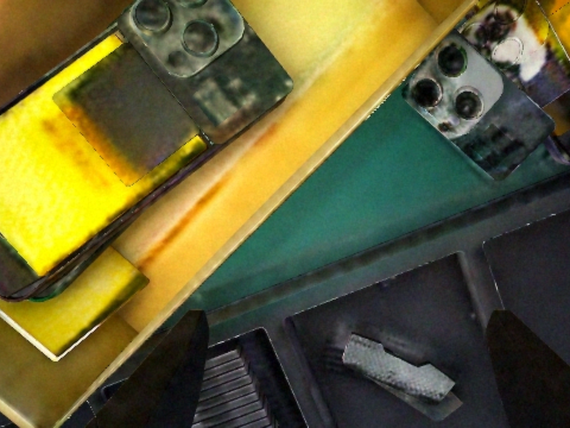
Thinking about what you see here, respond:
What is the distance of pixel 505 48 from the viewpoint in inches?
7.38

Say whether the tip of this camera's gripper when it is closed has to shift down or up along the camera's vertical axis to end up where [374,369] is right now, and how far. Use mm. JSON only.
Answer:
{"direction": "down", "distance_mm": 54}

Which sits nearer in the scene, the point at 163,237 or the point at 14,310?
the point at 14,310

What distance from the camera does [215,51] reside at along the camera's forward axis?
0.607 feet

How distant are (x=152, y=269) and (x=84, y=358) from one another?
0.180ft

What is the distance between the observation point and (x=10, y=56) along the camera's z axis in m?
0.182

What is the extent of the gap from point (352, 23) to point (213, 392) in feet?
0.661

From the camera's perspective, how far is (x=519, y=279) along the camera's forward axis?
0.218 meters

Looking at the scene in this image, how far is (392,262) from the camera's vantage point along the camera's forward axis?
0.674ft

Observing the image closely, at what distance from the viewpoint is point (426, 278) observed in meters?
0.222

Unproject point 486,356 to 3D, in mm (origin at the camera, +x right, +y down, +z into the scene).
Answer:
(112, 79, 226)

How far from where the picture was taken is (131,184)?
0.187m

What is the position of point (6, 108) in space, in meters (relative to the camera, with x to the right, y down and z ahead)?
(-0.117, -0.044, 0.189)

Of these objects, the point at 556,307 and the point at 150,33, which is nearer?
the point at 150,33

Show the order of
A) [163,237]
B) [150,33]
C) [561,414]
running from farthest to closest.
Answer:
[163,237] > [150,33] > [561,414]

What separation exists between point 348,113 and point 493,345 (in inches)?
5.58

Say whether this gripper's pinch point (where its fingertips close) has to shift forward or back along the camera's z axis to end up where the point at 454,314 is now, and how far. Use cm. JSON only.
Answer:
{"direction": "forward", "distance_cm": 10.9}

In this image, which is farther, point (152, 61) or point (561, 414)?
point (152, 61)

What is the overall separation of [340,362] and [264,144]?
12.7cm

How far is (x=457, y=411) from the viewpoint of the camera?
0.233 m

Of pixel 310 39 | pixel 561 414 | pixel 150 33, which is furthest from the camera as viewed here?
pixel 310 39

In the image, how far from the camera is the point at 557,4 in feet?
0.616

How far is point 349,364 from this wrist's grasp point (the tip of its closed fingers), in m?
0.122

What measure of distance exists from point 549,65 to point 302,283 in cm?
15.8

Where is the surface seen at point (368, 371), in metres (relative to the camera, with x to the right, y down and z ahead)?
(0.045, 0.085, 0.224)

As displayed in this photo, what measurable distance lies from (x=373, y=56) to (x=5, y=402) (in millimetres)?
220

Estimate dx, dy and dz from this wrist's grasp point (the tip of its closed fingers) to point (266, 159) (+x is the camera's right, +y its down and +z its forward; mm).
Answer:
(-27, -58, 112)
